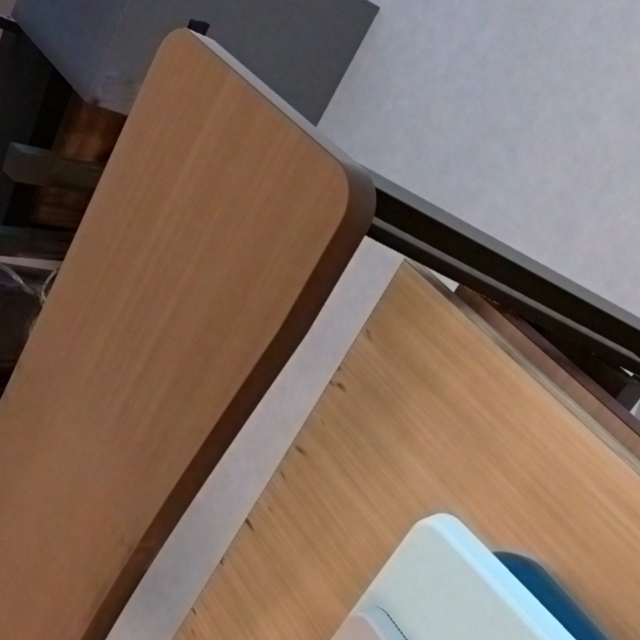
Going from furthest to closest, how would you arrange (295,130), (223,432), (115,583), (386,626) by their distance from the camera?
1. (115,583)
2. (223,432)
3. (295,130)
4. (386,626)

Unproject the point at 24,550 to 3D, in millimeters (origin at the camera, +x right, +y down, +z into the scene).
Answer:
(-147, 115, 429)

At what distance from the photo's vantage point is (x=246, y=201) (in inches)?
13.23

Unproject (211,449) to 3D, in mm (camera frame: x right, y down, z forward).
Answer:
(-44, 52, 345)

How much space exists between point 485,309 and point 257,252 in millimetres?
113

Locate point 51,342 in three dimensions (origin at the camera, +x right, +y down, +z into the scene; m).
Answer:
(-0.133, 0.011, 0.430)

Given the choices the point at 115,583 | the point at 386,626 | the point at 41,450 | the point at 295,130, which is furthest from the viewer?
the point at 41,450

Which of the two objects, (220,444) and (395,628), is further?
(220,444)

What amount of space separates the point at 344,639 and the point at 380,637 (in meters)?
0.016

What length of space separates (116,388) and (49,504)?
0.077 metres

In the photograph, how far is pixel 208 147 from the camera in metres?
0.357

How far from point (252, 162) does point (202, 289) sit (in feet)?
0.181

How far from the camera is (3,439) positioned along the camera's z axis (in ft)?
1.491

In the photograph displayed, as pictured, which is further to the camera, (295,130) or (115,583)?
(115,583)

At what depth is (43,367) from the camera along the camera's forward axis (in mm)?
433

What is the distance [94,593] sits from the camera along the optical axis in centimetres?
38.2

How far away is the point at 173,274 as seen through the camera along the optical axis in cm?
36.5

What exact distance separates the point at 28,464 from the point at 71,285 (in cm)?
9.4

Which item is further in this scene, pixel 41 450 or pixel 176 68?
pixel 41 450

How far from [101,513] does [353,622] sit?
5.92 inches

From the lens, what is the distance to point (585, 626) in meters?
0.298

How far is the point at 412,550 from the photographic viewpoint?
27.8cm

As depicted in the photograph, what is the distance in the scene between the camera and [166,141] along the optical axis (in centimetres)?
37.8
